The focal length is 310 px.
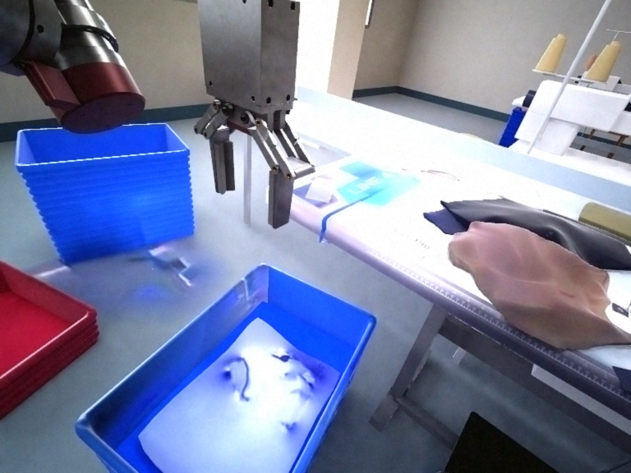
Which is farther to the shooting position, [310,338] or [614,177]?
[614,177]

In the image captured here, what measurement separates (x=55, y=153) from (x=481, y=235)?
6.291ft

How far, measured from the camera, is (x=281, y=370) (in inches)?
35.31

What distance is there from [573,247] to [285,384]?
0.766 m

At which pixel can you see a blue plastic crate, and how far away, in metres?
[126, 410], 0.737 metres

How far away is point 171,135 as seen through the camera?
1.692 metres

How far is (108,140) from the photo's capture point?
5.431 ft

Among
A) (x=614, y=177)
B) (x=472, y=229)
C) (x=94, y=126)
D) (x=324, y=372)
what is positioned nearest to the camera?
(x=94, y=126)

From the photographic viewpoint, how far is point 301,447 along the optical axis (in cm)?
76.5

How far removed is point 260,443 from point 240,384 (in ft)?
0.509

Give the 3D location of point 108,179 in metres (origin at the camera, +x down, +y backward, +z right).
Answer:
(-0.252, -1.377, -0.914)

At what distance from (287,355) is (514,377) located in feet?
2.127

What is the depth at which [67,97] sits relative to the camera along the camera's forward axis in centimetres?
24.3

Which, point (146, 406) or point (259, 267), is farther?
point (259, 267)

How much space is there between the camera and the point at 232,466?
686mm

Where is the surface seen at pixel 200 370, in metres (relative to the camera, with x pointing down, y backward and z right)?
(0.394, -0.916, -0.336)

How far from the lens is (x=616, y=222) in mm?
960

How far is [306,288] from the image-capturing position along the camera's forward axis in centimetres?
104.1
